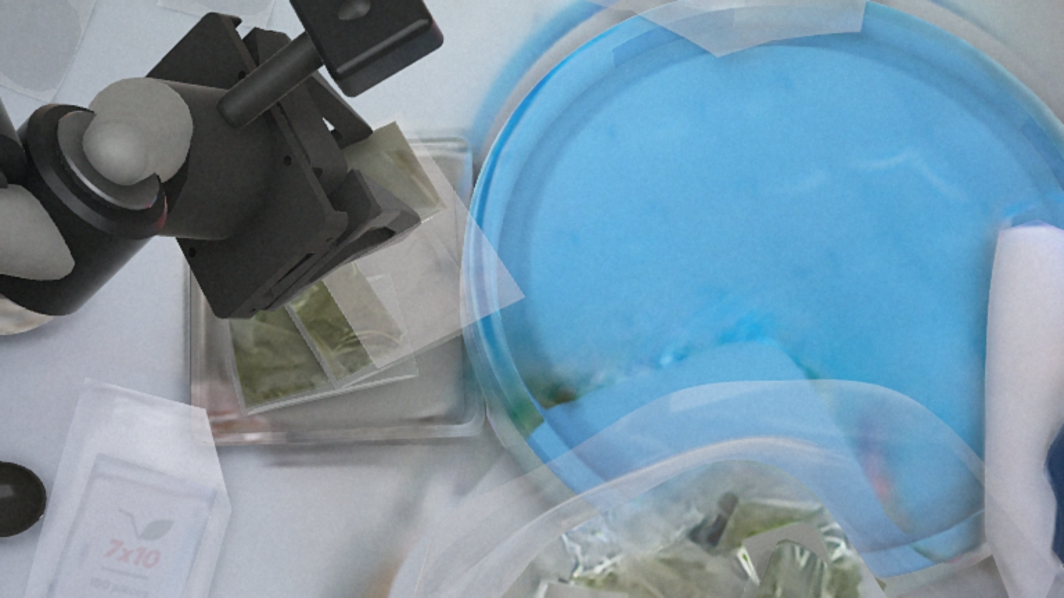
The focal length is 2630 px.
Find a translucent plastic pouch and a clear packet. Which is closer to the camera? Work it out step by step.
Translucent plastic pouch: pixel (128, 500), depth: about 126.0 cm
Clear packet: pixel (434, 267), depth: about 104.2 cm
Compare the depths: 104.2 < 126.0
Closer: clear packet
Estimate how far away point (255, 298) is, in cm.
98.0
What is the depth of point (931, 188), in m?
1.340
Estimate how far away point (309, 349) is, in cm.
129.0
